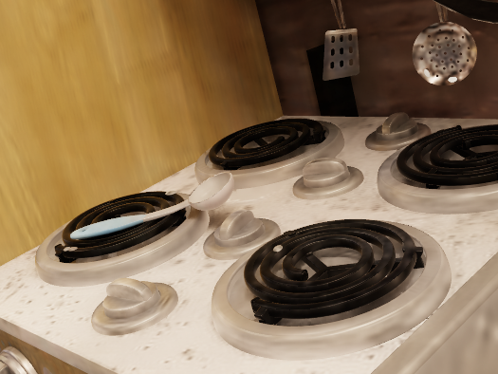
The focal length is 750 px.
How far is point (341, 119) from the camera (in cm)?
72.9
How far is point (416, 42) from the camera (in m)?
0.57
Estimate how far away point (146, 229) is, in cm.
53.4
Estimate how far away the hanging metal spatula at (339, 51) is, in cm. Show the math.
Actual size: about 4.0 cm
Endpoints: (338, 30), (341, 77)
Apparent size = sqrt((341 - 338)^2 + (77 - 30)^2) = 47 px
Depth = focal length * actual size / apparent size = 750 * 4.0 / 47 = 63.8 cm
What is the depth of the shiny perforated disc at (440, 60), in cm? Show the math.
Actual size: about 4.7 cm
Endpoints: (429, 82), (459, 25)
Apparent size = sqrt((459 - 429)^2 + (82 - 25)^2) = 64 px
Depth = focal length * actual size / apparent size = 750 * 4.7 / 64 = 55.1 cm
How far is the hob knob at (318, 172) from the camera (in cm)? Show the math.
Actual size: about 3.4 cm
Endpoints: (303, 176), (346, 167)
Apparent size = sqrt((346 - 303)^2 + (176 - 167)^2) = 44 px
Depth = focal length * actual size / apparent size = 750 * 3.4 / 44 = 58.0 cm
